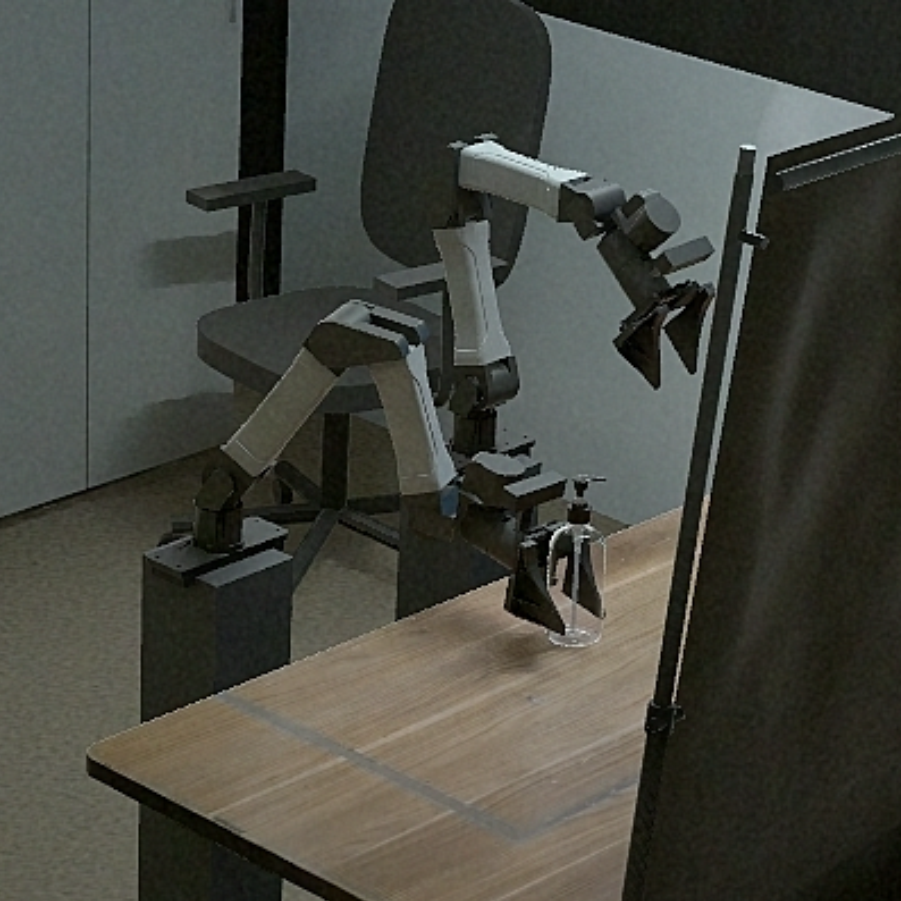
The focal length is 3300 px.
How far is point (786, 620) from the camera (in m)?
3.40
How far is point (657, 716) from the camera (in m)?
3.25
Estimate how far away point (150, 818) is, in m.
4.47
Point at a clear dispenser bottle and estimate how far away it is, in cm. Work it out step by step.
Position in the image: (568, 545)
Opposite edges: (572, 646), (578, 524)
Size in pixels = sqrt((578 - 572)^2 + (646 - 524)^2) = 122 px
True size ≈ 15.5 cm
Distance = focal length * true size / size in pixels = 3300 * 15.5 / 122 = 419.3 cm
